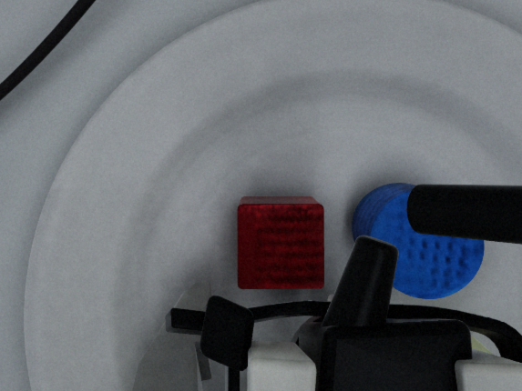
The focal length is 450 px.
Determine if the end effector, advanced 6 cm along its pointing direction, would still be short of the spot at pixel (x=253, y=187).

no

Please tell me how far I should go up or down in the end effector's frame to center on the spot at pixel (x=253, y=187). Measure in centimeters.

1.1 up

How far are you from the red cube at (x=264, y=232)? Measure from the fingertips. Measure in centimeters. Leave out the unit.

1.6

